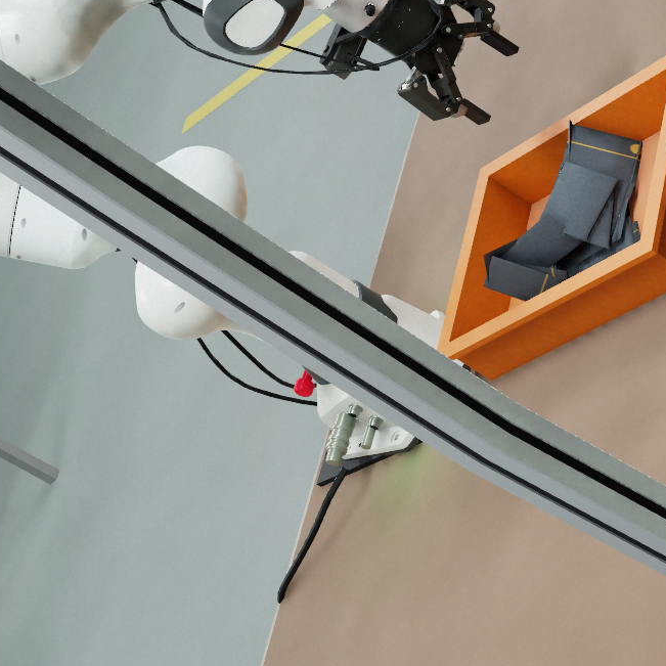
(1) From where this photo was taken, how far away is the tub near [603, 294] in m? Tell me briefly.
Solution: 2.45 m.
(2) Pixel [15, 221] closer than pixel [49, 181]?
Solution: no
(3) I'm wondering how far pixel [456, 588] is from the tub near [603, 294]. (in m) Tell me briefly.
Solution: About 0.35 m.
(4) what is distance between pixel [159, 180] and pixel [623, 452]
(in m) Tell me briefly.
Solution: Around 1.05 m.
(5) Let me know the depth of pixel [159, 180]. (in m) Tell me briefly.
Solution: 1.39 m, roughly.
